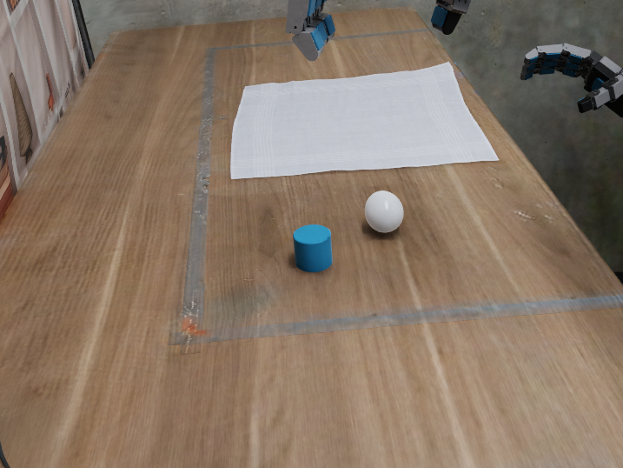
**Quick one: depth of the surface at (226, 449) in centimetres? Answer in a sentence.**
Along the camera's viewing axis, the surface at (226, 449) is 64.4 cm out.

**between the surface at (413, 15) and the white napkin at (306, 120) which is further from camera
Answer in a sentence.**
Of the surface at (413, 15) and the white napkin at (306, 120), the one with the larger depth is the surface at (413, 15).

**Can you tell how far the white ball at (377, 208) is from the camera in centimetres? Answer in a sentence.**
The estimated depth of the white ball at (377, 208) from the camera is 91.0 cm.

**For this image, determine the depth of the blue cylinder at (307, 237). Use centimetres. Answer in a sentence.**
Seen from the camera, the blue cylinder at (307, 237) lies at a depth of 86.2 cm.

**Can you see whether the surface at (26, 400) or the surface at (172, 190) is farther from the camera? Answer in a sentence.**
Looking at the surface at (26, 400) and the surface at (172, 190), the one further back is the surface at (172, 190).

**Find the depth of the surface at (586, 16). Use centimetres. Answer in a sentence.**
In camera coordinates, the surface at (586, 16) has a depth of 192.7 cm.

